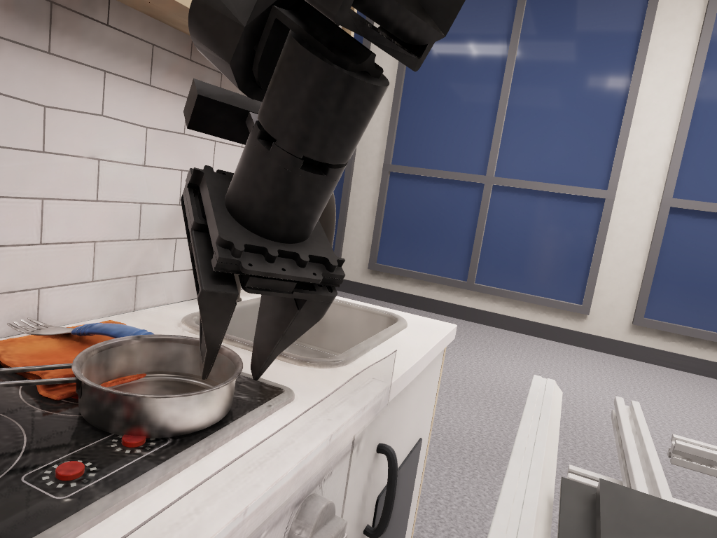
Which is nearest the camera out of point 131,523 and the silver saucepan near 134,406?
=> point 131,523
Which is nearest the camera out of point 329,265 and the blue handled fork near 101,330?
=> point 329,265
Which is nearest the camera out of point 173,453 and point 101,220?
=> point 173,453
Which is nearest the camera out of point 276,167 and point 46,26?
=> point 276,167
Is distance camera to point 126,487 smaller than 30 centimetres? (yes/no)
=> Yes
